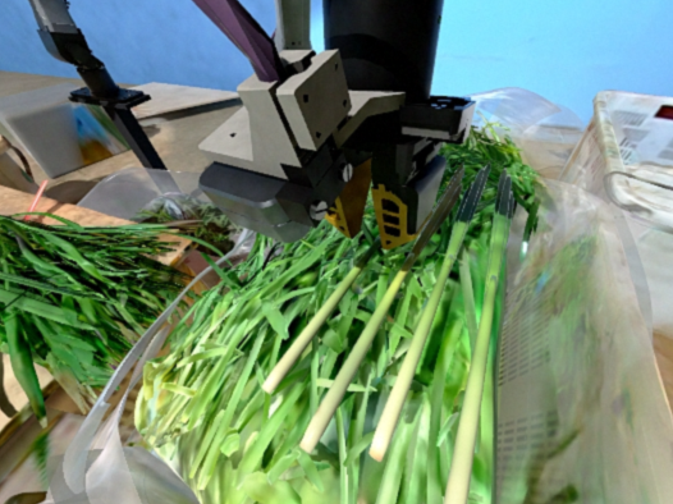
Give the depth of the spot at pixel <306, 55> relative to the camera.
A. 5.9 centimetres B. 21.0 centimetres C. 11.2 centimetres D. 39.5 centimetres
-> A. 5.9 centimetres
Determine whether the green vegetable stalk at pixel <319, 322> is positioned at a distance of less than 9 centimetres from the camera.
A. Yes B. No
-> B. No
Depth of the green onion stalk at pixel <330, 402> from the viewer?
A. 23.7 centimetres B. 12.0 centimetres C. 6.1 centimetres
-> B. 12.0 centimetres
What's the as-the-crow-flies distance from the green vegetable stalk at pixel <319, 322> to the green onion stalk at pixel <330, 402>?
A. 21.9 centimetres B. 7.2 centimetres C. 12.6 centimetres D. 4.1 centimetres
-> D. 4.1 centimetres
